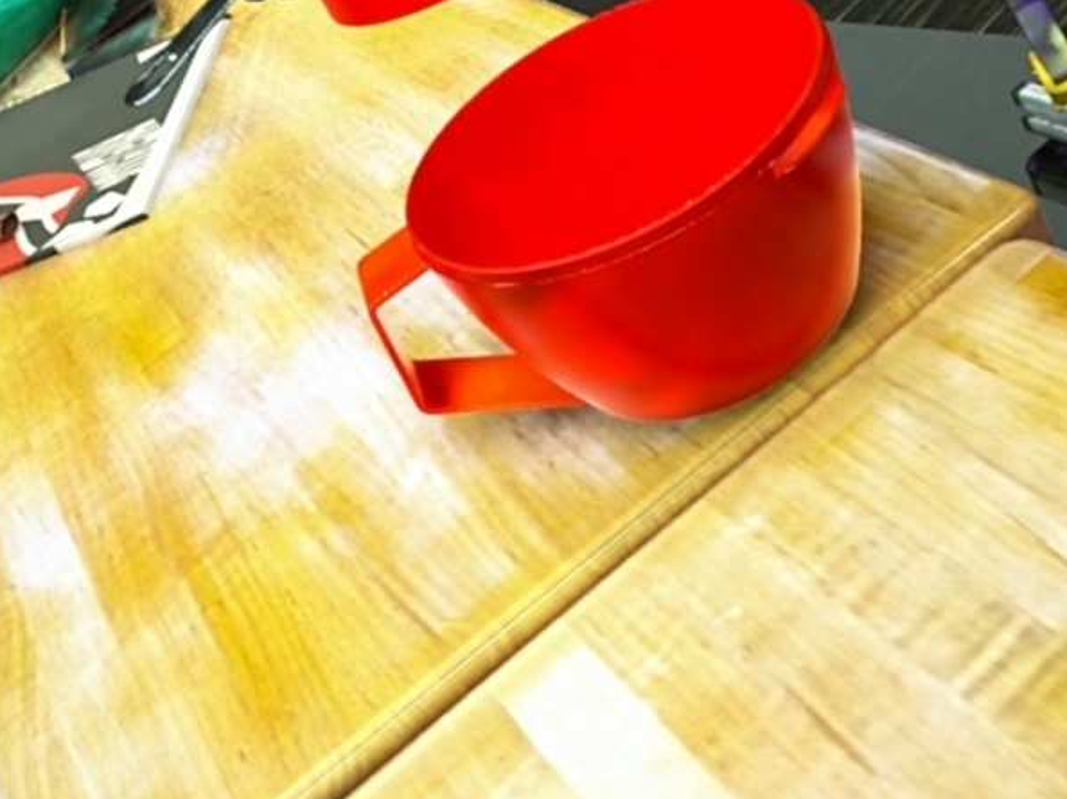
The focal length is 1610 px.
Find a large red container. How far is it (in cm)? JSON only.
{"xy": [627, 189], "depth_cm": 55.8}
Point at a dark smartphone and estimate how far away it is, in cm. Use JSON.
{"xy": [137, 18], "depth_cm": 102.6}
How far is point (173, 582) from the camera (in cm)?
54.7
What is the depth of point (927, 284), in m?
0.482
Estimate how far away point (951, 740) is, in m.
0.356
